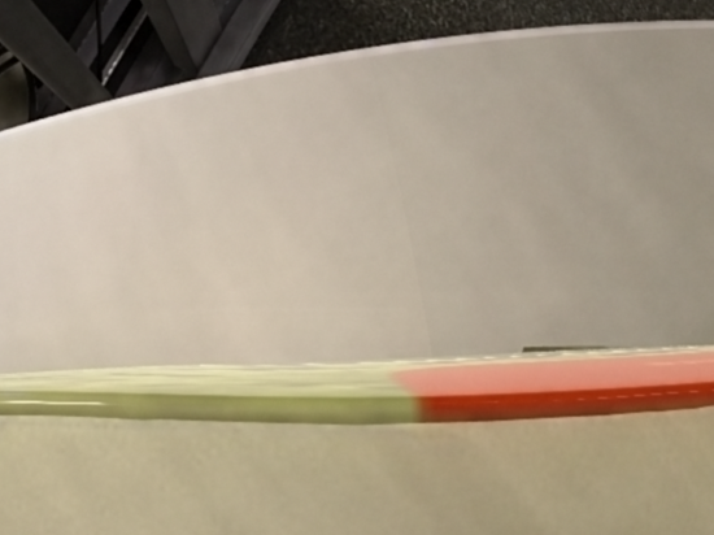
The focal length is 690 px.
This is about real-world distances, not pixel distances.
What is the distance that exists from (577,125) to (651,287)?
0.146 ft

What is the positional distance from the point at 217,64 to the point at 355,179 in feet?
2.96

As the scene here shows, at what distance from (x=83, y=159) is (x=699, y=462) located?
6.12 inches

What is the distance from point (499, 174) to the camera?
166 mm

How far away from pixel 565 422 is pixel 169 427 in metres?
0.02

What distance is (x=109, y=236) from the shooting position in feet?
0.52

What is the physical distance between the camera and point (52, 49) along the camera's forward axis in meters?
0.53

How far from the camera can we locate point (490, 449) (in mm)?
39

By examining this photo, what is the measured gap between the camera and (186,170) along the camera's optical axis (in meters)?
0.16

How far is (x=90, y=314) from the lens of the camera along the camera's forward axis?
156 millimetres

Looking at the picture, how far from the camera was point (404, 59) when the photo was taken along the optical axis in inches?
6.61

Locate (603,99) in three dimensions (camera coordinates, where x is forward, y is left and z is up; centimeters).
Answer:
(17.0, -6.5, 4.5)

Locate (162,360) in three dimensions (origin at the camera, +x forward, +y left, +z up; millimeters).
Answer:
(156, 45, -22)

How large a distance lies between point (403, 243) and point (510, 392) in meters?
0.12

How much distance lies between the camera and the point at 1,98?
2.011 ft

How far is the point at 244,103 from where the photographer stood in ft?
0.54

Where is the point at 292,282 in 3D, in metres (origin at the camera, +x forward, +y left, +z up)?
(0.160, 0.015, -0.003)
